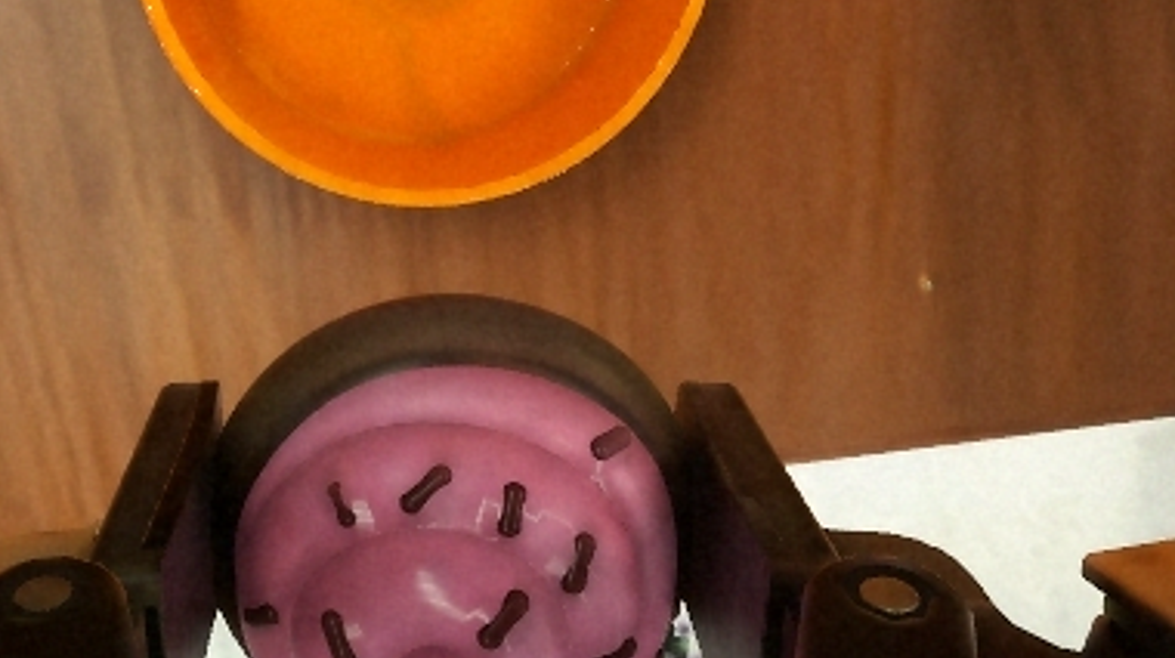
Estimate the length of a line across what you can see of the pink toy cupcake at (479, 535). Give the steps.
True span ≈ 4.8 cm
Edges: (210, 535), (691, 535)
Apparent span = 691 − 210 = 481 px
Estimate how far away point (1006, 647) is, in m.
0.096
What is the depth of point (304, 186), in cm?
23.0
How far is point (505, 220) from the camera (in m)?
0.233
